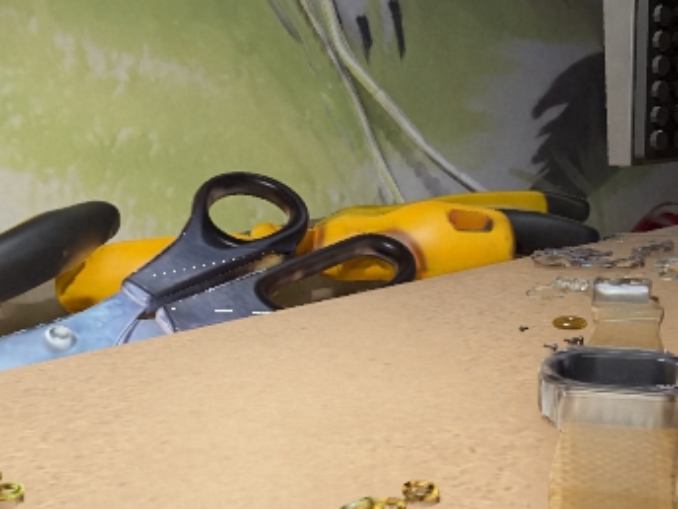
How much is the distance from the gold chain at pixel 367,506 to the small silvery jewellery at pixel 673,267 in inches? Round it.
7 in
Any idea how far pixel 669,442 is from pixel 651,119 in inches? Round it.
2 in
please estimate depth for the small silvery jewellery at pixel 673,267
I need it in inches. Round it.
11 in
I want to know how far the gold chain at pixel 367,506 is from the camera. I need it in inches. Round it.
4 in
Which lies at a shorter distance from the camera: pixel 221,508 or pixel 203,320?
pixel 221,508
